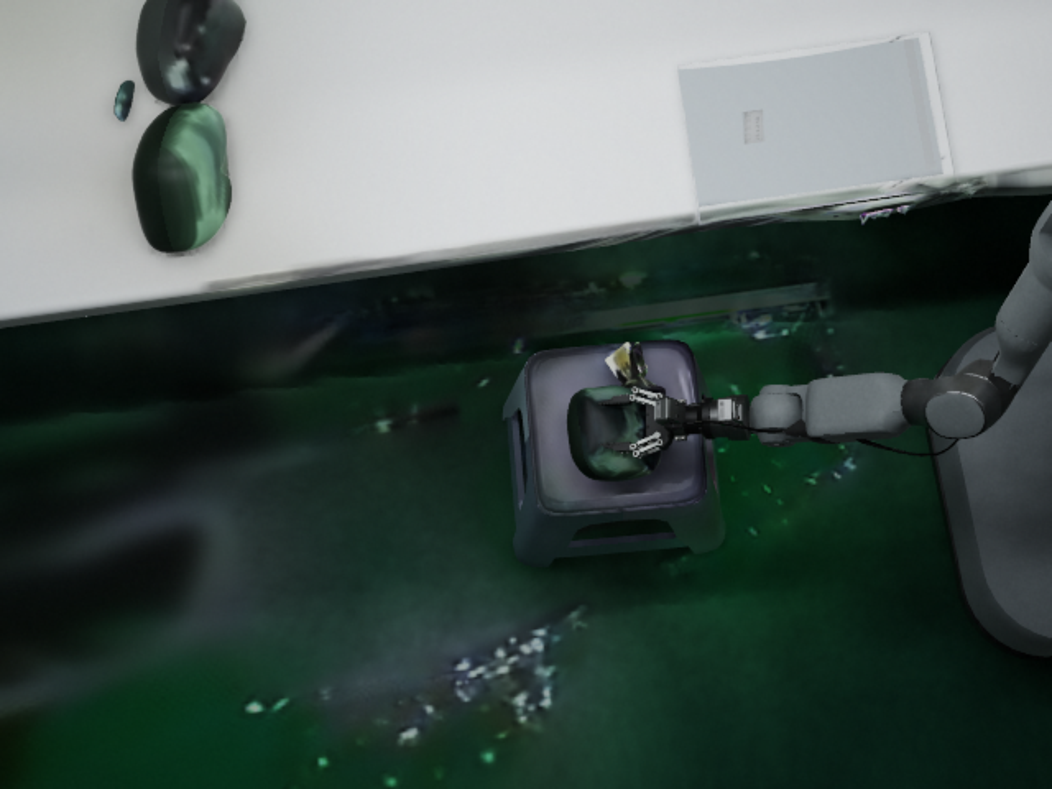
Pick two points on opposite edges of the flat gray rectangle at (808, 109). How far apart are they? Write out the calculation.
Real size ≈ 23.2 cm
Opposite edges: (801, 56), (819, 190)
Size in pixels = √((819 − 801)² + (190 − 56)²) = 135 px
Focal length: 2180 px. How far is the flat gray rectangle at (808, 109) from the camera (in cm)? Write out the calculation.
Distance from the camera = focal length × real size / size in pixels = 2180 × 23.2 / 135 = 374.6 cm
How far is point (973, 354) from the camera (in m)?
3.921
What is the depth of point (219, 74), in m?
3.594
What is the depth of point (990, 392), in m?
3.256
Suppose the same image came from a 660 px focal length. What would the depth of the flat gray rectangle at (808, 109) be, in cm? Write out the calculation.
Distance from the camera = focal length × real size / size in pixels = 660 × 23.2 / 135 = 113.4 cm
